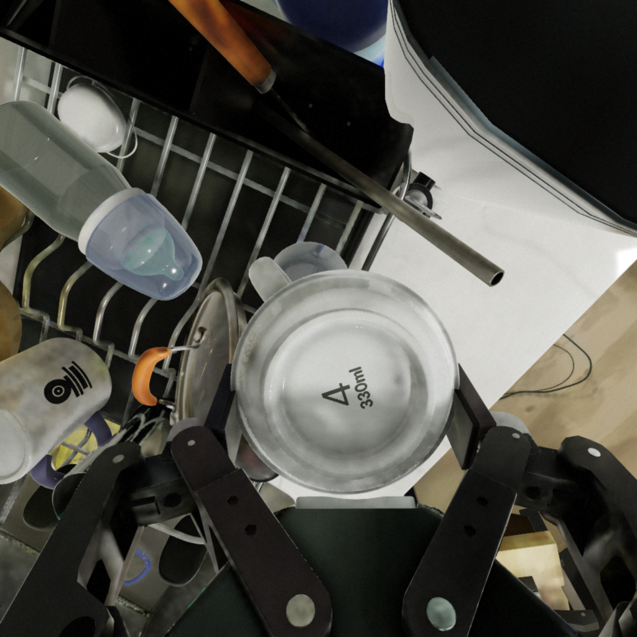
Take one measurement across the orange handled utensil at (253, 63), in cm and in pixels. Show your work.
Physical size ≈ 1.4 cm
Endpoints: (242, 75), (262, 55)
Apparent size = √((262 - 242)² + (75 - 55)²) = 28 px
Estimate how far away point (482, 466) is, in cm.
10.6
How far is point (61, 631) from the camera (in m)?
0.071
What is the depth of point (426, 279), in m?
0.364
